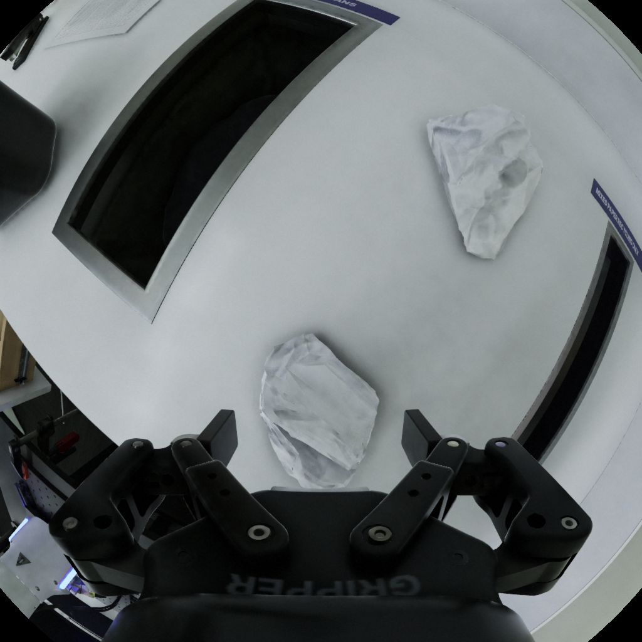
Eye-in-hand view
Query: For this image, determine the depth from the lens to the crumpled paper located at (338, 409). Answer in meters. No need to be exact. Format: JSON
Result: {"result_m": 0.16}
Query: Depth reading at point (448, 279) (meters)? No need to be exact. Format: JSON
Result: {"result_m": 0.19}
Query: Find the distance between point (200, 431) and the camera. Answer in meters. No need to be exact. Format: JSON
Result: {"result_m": 0.20}
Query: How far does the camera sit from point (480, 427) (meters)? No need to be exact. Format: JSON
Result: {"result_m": 0.20}
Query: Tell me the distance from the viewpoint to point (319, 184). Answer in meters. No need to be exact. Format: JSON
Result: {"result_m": 0.19}
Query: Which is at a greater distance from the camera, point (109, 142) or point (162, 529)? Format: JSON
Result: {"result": "point (162, 529)"}
